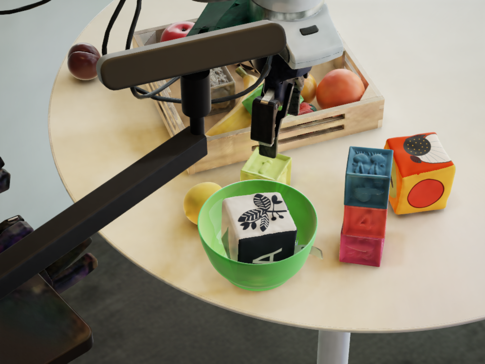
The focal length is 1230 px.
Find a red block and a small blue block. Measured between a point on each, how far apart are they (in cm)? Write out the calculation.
Red block: pixel (372, 225), depth ≈ 155.4 cm
Small blue block: pixel (368, 165), depth ≈ 151.4 cm
Offset in the image plane ≈ 7.6 cm
Depth offset = 155.4 - 151.4 = 4.0 cm
Straight-line distance = √(offset in the image plane² + depth offset²) = √(7.6² + 4.0²) = 8.6 cm
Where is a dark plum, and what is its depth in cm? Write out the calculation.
Pixel: (77, 65)
Edges: (80, 79), (86, 42)
Size in the image = √((86 - 80)² + (79 - 42)²) = 37 px
True size ≈ 5.7 cm
Distance = focal length × true size / size in the image = 1230 × 5.7 / 37 = 189.5 cm
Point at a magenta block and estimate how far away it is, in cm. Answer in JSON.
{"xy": [365, 247], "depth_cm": 158.1}
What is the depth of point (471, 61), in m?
1.92
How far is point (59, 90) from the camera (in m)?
1.87
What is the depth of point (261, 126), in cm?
144.4
